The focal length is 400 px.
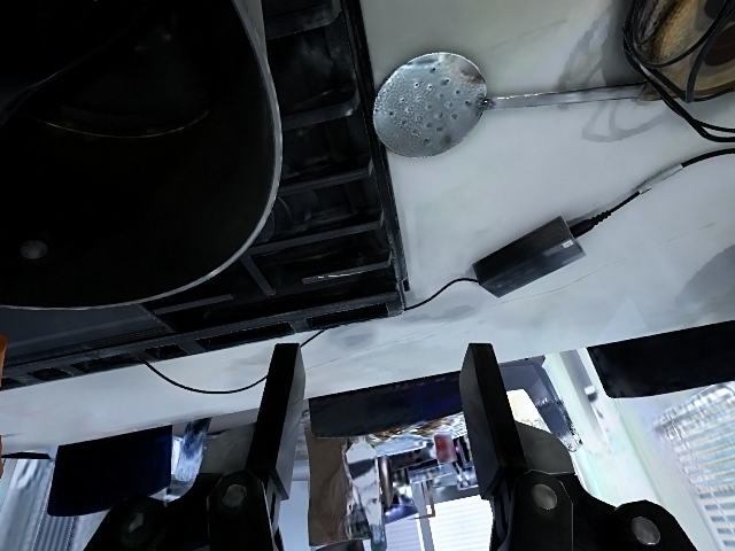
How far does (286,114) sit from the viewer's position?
10.21 inches

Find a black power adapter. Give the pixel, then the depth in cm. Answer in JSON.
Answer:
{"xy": [513, 260], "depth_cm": 44.7}

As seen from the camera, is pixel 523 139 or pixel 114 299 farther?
pixel 523 139

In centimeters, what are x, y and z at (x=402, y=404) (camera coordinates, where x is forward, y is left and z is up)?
(95.4, -8.3, -30.8)

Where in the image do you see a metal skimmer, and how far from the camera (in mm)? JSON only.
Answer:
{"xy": [389, 94], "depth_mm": 285}

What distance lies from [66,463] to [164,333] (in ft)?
3.682

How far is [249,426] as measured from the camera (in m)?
0.103

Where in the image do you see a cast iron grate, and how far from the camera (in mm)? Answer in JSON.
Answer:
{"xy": [350, 106], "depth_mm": 259}

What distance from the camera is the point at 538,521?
0.082 meters

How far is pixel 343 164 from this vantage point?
0.310 metres

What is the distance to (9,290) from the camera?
0.176 metres

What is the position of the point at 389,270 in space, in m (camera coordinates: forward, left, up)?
(0.440, -0.025, 0.006)

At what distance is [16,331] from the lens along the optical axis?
0.429 meters

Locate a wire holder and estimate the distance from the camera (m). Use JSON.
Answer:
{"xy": [663, 94], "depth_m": 0.270}

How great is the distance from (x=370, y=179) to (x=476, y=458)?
0.255 meters

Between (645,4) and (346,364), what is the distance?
1.919ft

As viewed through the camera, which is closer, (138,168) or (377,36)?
(138,168)

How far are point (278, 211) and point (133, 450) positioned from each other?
1093mm

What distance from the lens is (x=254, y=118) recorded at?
0.573 feet

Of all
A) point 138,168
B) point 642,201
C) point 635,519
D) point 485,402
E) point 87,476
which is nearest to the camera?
point 635,519

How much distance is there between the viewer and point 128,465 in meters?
1.127
